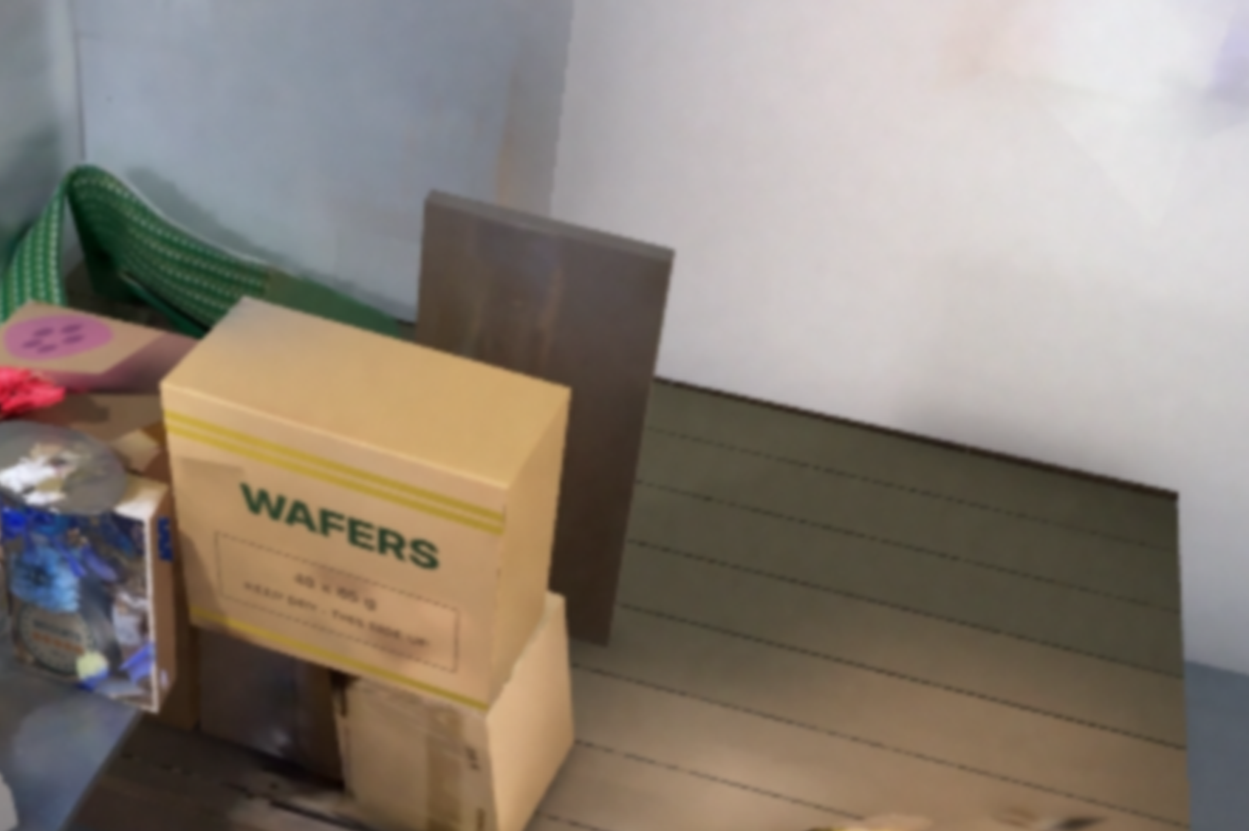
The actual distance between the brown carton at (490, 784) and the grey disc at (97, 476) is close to 0.74 m.
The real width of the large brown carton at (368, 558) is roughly 0.56 m.
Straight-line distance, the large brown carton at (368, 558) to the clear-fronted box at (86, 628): 0.53 m.
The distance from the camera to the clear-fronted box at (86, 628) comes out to 2.76 m.
